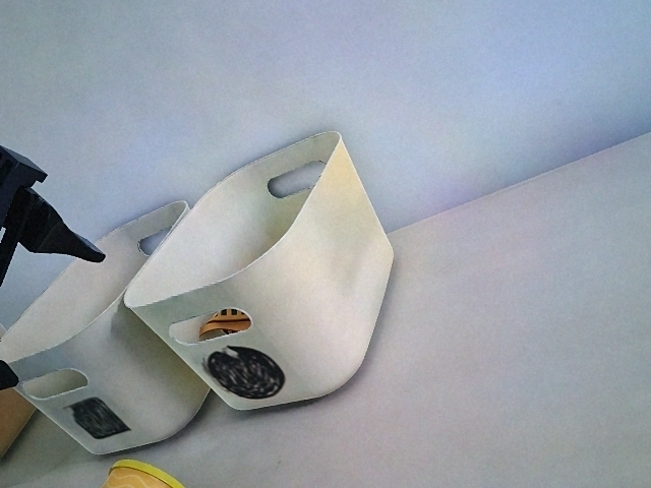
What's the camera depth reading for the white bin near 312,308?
0.459 m.
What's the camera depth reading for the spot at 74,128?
0.675 m.
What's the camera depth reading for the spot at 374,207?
0.669 m.
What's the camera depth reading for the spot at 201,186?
0.690 m.
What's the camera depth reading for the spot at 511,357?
0.429 m.
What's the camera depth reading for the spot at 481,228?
0.589 m.
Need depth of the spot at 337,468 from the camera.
0.428 m.
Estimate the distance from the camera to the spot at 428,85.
0.587 m.
